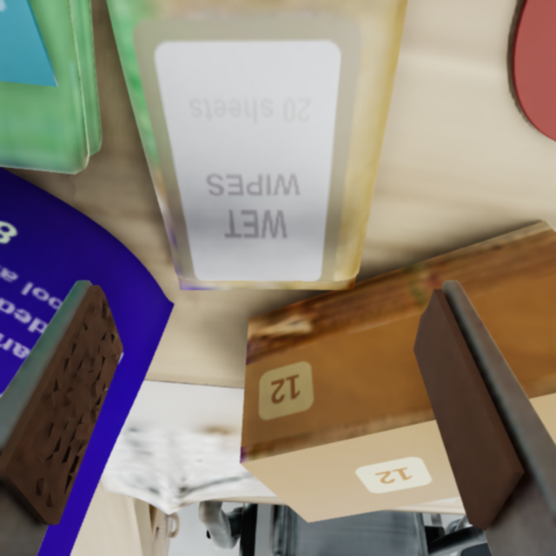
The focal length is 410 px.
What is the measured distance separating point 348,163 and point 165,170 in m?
0.057

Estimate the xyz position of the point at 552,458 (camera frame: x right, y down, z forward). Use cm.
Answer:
(4.7, 3.1, 6.9)

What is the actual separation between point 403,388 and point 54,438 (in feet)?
0.386

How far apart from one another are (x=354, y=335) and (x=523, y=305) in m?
0.067

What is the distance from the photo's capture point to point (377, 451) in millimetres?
156

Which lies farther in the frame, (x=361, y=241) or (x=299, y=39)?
(x=361, y=241)

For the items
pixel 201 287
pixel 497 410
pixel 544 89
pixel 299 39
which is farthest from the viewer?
pixel 201 287

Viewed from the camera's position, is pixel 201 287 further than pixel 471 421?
Yes

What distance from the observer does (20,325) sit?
14.4cm

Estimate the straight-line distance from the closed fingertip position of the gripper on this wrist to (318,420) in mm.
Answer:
68

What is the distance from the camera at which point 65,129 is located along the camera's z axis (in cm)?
12.4

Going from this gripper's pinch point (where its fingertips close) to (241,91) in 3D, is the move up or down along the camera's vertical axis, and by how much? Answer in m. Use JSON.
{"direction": "up", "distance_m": 0.062}

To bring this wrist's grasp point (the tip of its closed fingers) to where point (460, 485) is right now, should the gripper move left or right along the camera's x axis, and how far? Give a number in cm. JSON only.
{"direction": "right", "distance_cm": 4.2}

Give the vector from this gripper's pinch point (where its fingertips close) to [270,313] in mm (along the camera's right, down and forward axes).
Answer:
(-1, 8, 104)

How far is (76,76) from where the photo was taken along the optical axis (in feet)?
0.389

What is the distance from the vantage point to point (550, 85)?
0.463 ft

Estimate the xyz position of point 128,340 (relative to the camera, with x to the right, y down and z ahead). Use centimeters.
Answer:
(-6.7, 2.8, 18.0)

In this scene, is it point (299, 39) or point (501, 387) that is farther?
point (299, 39)

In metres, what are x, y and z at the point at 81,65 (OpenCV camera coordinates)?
(-0.061, -0.066, 0.127)

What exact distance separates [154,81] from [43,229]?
86mm

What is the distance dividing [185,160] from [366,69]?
5.7 centimetres

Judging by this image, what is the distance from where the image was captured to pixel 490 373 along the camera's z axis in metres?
0.082

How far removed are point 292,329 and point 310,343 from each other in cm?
1.5

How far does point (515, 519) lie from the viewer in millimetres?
72

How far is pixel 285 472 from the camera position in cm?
16.7

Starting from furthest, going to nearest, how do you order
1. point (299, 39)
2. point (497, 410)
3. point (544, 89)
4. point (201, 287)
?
point (201, 287) > point (544, 89) > point (299, 39) > point (497, 410)

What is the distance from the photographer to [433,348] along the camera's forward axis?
0.104 m
